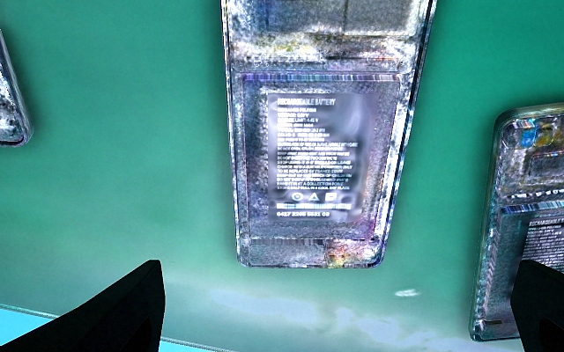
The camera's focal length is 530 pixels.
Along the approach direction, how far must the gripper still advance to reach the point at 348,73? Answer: approximately 3.5 in
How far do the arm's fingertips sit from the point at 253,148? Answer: approximately 3.9 in
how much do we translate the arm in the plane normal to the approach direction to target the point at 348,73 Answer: 0.4 in to the right; 1.0 in up
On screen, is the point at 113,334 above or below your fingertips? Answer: below
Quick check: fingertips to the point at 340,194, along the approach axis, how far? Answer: approximately 4.0 in
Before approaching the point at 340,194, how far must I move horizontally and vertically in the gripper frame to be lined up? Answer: 0.5 in to the right; 1.3 in down
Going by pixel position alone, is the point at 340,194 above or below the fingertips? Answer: above
